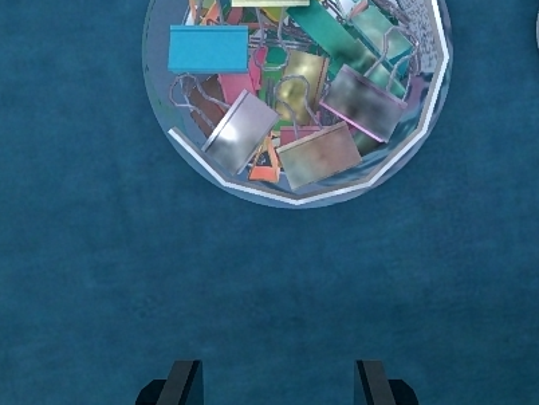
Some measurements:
Query: In tool terms, how much left/right and up/down until the tool tip points at the binder clip near (204,46)? Tell me briefly.
Result: Roughly 24 mm left and 94 mm up.
Query: In tool terms, how much left/right and up/down until the tool tip points at pixel (369,31)? Tell me briefly.
Result: Roughly 31 mm right and 100 mm up.
Query: In tool terms, how much left/right and up/down until the tool tip points at pixel (343,89)? Tell me briefly.
Result: Roughly 21 mm right and 80 mm up.
Query: Along the gripper's pointing direction, would the binder clip near (204,46) lie beyond a 65 mm advance? True or false?
Result: False.
Query: What's the distance from my viewpoint to pixel (369,31)? Tell me briefly.
Result: Depth: 203 mm.
Query: How far ahead of the fingertips is pixel (343,89), measured along the gripper's pointing direction? Tell me briefly.
Result: 48 mm from the fingertips.
